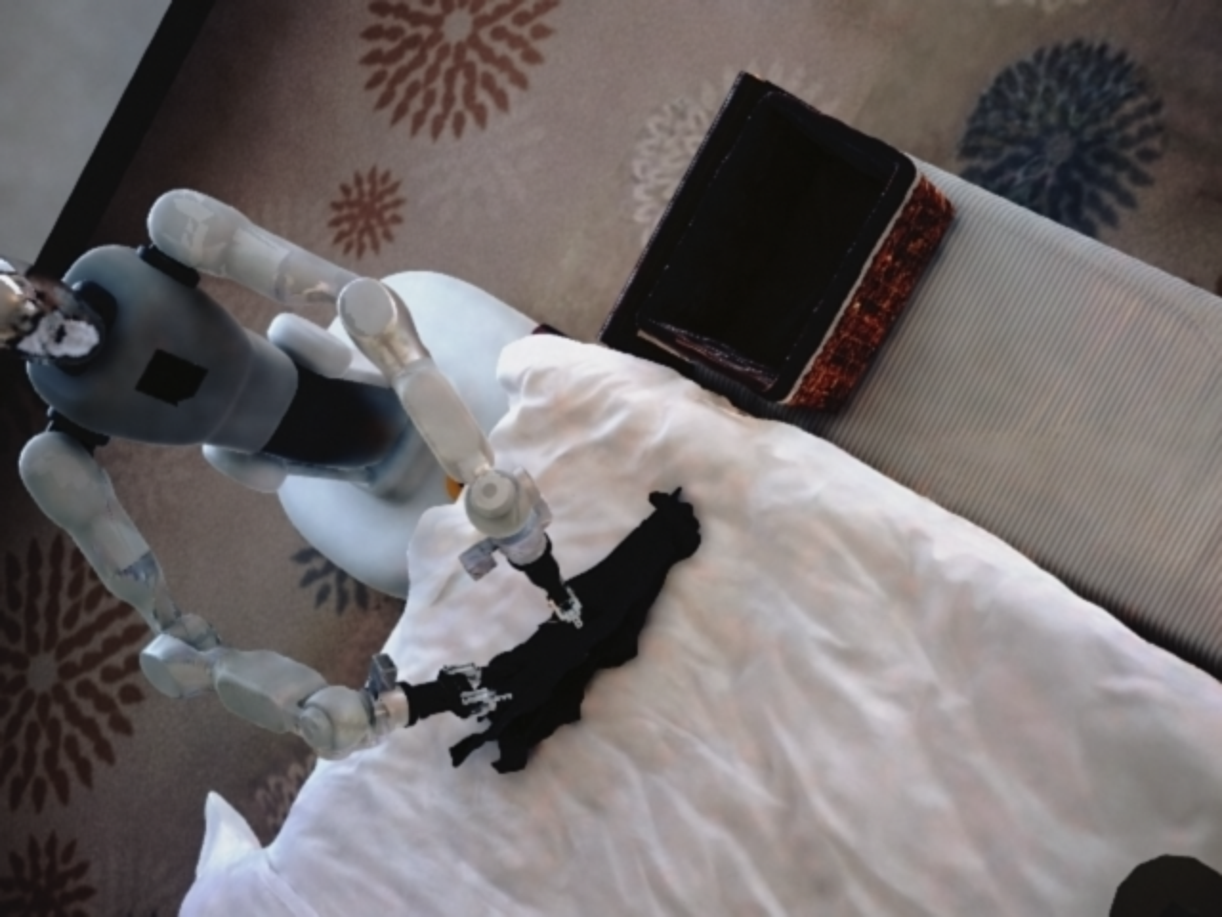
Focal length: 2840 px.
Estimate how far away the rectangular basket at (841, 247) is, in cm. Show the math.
Actual size ≈ 42.4 cm
Edge pixels: (731, 381), (868, 135)
Size in pixels = √((868 − 731)² + (381 − 135)²) = 282 px
Depth = focal length × actual size ÷ size in pixels = 2840 × 42.4 ÷ 282 = 427.0 cm
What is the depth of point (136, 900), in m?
5.57
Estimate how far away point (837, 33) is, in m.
5.15
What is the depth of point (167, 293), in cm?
423.7
